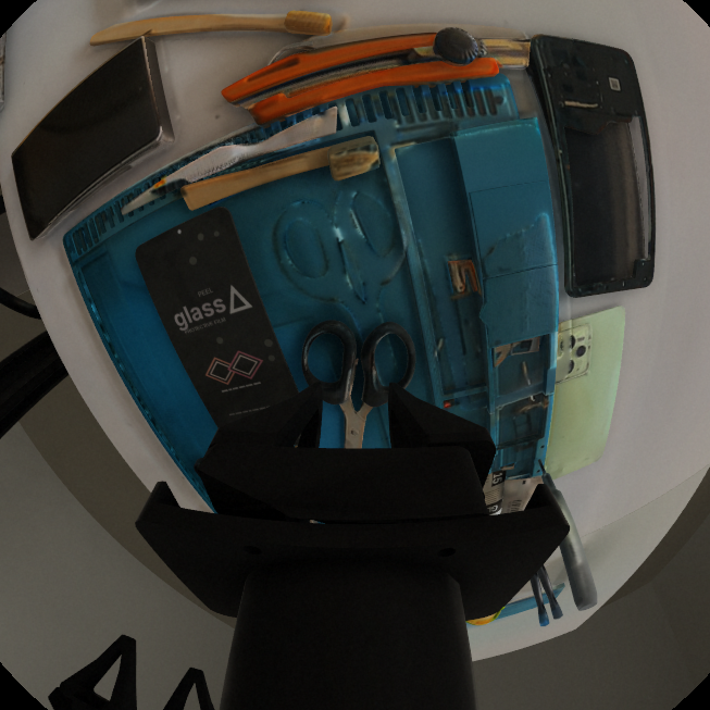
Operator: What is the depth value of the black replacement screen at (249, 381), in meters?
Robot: 0.202 m
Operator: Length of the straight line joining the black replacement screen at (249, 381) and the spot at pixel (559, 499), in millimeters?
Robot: 227 mm
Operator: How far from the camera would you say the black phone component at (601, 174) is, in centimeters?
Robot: 13.6 cm
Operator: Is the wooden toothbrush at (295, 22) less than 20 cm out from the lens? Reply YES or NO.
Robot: YES
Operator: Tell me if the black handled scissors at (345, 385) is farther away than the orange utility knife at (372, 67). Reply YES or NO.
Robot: YES
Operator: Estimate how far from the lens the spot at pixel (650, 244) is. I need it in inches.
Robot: 5.9 in
